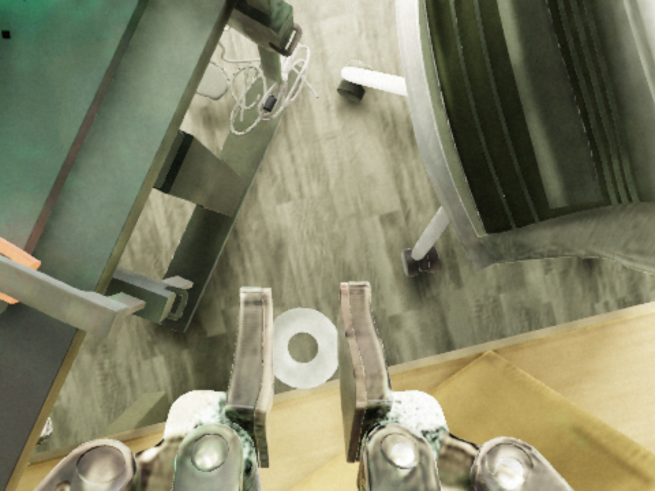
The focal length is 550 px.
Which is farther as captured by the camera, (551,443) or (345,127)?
(345,127)

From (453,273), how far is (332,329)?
1.101 metres

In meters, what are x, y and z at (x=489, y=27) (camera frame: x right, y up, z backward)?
(0.173, 0.233, -0.596)

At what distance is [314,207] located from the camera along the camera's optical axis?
119.7 centimetres

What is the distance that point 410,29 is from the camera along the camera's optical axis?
0.701 m

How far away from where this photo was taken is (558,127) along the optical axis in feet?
1.697

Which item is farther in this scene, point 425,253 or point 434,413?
point 425,253

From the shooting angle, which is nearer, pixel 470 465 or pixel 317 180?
pixel 470 465

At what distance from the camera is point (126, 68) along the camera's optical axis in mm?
332

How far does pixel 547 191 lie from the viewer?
1.837 ft

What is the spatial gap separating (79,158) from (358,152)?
0.907 m

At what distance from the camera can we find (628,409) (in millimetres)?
501

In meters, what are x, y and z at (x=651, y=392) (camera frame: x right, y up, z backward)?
(0.288, -0.130, -0.502)

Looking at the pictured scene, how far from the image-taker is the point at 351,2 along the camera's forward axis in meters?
1.192

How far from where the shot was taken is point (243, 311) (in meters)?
0.123

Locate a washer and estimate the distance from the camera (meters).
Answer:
[299, 317], 0.144 meters

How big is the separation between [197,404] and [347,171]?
111.0 cm

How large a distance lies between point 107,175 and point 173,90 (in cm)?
6.6
